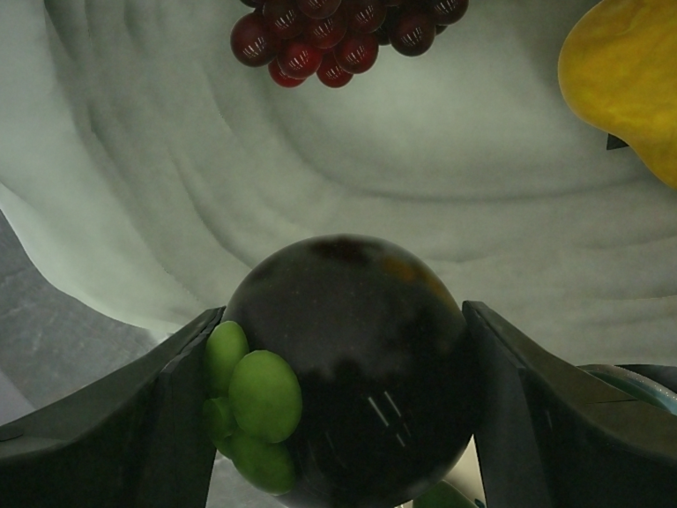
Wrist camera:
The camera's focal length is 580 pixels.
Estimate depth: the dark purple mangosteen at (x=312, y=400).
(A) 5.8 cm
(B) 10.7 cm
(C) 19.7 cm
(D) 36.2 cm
(B) 10.7 cm
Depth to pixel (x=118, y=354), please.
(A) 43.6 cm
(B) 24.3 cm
(A) 43.6 cm
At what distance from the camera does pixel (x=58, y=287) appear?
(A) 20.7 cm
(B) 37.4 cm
(A) 20.7 cm
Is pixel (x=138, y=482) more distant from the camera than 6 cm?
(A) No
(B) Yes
(B) Yes
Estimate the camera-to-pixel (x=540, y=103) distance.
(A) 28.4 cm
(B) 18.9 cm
(A) 28.4 cm
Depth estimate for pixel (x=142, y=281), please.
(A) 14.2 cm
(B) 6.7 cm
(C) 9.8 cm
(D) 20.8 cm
(D) 20.8 cm
